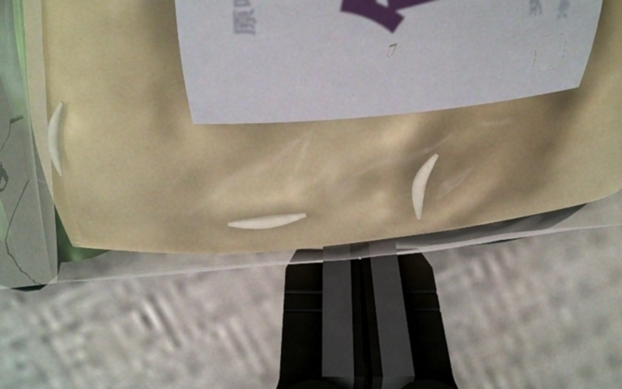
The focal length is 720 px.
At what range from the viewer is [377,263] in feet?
0.429

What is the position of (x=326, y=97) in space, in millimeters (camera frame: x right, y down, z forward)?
(2, -14, 107)

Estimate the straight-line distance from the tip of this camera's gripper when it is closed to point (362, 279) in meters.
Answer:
0.012

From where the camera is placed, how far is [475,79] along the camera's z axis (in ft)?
0.350

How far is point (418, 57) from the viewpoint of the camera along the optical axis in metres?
0.105

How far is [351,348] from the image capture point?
0.384ft

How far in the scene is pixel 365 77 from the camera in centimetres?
10.6

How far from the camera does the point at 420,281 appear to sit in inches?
5.23

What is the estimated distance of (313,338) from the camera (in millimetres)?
124

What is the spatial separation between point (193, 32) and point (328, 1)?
0.020 metres

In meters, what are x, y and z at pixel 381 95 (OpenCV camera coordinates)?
(0.010, -0.015, 0.107)

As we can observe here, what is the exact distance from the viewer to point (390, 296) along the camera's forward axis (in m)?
0.125

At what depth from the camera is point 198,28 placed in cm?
10.3

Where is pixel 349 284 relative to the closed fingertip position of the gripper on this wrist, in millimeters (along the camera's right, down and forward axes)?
(-2, -1, -16)

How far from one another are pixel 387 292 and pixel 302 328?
1.6 centimetres

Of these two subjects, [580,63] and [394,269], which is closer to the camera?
[580,63]

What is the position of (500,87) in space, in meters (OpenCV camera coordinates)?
(0.028, -0.016, 0.107)

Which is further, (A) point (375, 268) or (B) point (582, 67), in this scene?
(A) point (375, 268)

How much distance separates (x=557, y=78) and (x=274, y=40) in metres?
0.043

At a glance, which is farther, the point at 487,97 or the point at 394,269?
the point at 394,269

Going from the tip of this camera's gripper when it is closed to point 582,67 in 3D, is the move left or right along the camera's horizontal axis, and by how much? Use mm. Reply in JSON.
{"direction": "right", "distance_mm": 32}

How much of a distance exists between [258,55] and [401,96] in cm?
2.2
